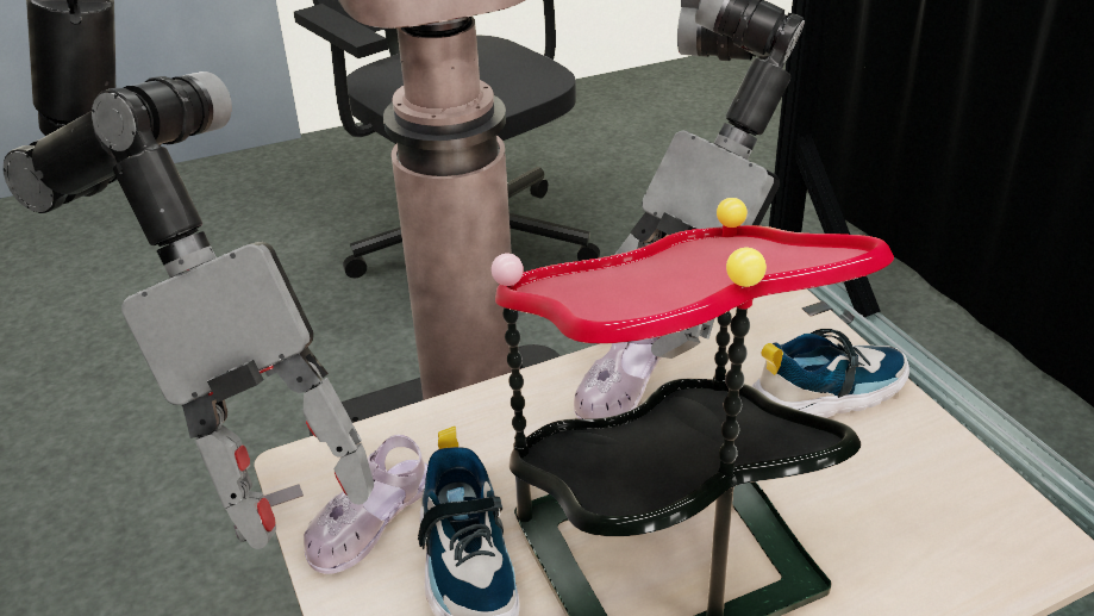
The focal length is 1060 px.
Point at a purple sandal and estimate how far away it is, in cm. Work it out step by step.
Position in the image: (339, 523)
Edges: (310, 567), (420, 449)
Size in pixels = √((420 − 310)² + (567 − 449)²) = 161 px
Real size ≈ 17.5 cm
Depth = focal length × real size / size in pixels = 1060 × 17.5 / 161 = 115.2 cm
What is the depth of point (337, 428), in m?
1.020
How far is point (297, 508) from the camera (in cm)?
121.2
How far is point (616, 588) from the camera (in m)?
1.122
